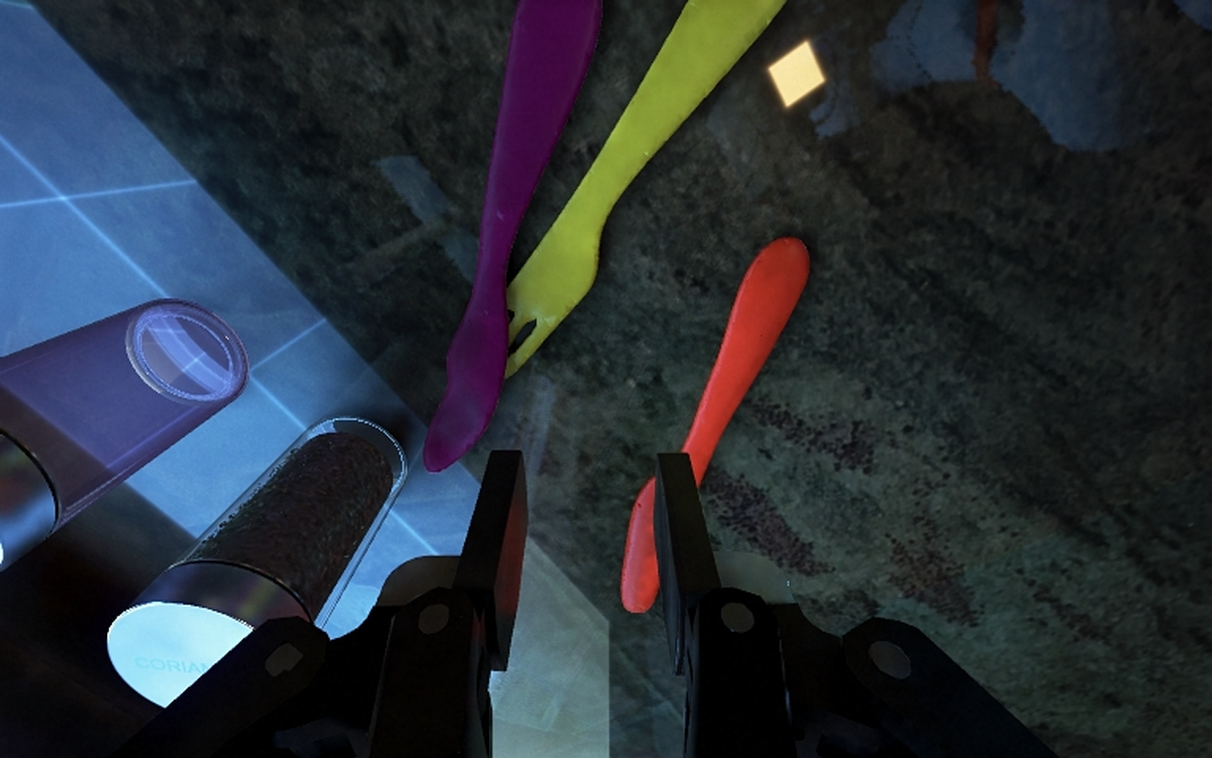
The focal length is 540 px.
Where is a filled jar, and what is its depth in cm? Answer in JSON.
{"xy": [311, 495], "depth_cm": 16.5}
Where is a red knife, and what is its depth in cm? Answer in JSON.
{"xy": [759, 286], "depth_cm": 18.3}
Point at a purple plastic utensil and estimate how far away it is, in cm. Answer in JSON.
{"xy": [538, 75], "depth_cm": 15.6}
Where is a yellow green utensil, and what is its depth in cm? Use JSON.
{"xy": [553, 273], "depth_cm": 18.0}
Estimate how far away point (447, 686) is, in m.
0.068
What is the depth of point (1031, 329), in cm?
19.4
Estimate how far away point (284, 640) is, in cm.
7.4
